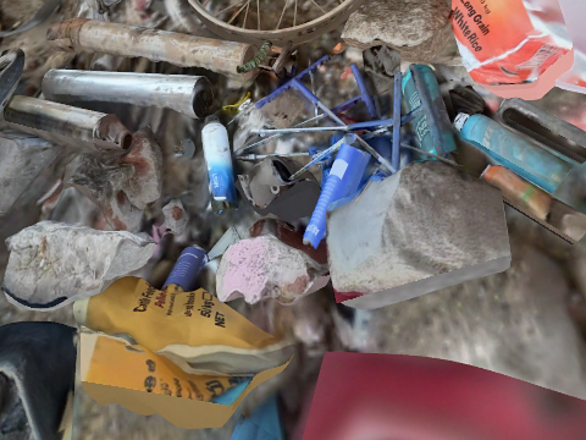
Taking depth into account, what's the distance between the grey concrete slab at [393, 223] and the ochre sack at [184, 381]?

approx. 0.446 metres

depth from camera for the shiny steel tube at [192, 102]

approx. 1.159 metres

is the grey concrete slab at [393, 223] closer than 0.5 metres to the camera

no

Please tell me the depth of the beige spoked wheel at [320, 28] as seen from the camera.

approx. 1.181 metres

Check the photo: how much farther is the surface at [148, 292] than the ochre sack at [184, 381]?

approx. 0.137 metres

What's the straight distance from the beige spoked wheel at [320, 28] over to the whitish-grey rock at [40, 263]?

approx. 0.774 metres

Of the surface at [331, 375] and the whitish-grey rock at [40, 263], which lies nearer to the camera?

the surface at [331, 375]

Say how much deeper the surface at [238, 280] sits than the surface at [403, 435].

approx. 0.177 metres

